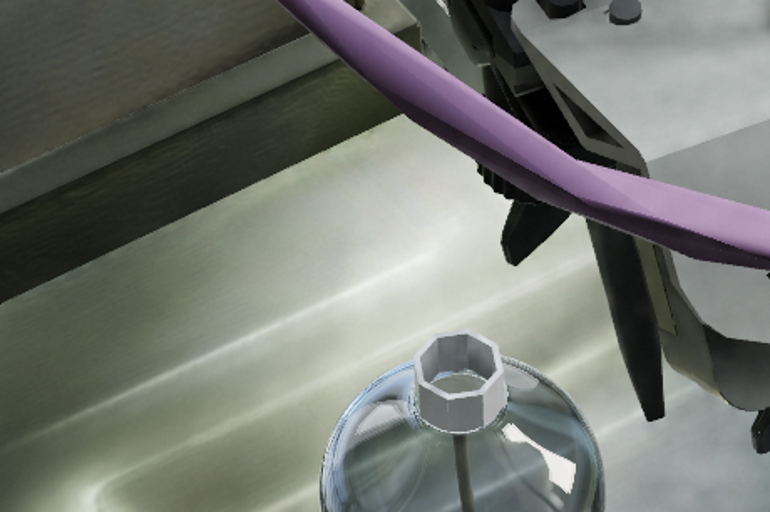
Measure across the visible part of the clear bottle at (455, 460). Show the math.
Actual size ≈ 6.7 cm
Edges: (323, 460), (602, 460)
Apparent size = 602 - 323 = 279 px
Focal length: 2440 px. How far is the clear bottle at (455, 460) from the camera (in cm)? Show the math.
Depth = focal length × actual size / apparent size = 2440 × 6.7 / 279 = 58.6 cm
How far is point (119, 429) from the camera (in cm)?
69.1
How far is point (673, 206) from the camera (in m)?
0.296
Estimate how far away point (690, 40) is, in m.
0.371
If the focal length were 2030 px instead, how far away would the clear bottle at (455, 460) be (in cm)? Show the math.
Depth = focal length × actual size / apparent size = 2030 × 6.7 / 279 = 48.7 cm
